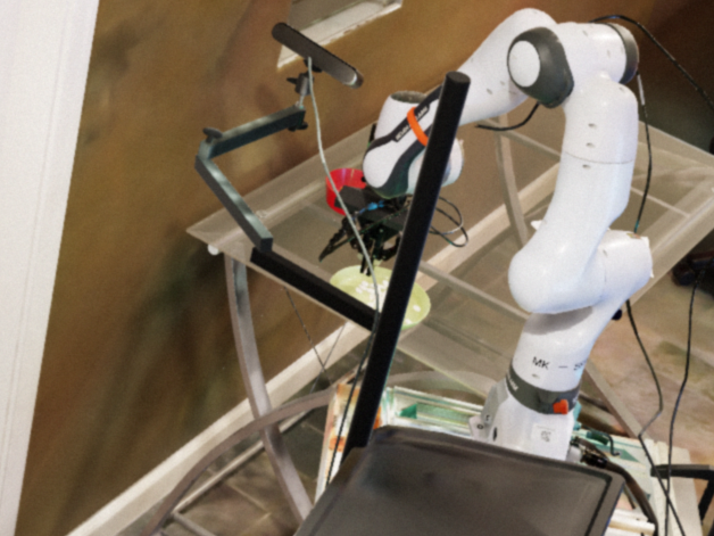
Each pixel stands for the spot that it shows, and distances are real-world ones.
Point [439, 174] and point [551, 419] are 62 cm apart.
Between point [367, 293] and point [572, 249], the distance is 62 cm.
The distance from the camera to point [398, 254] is 231 cm.
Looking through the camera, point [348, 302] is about 240 cm away.
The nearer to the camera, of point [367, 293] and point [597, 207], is point [597, 207].
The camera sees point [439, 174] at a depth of 223 cm.
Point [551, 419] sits 270 cm from the camera.
